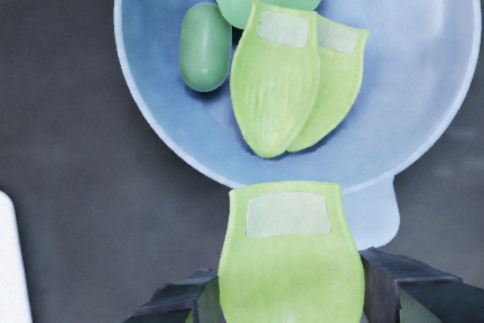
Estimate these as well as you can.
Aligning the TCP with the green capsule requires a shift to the left.
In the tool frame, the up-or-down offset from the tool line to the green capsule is 26 mm up.
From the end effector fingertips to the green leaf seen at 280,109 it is 103 mm.
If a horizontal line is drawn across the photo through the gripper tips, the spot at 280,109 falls above it.
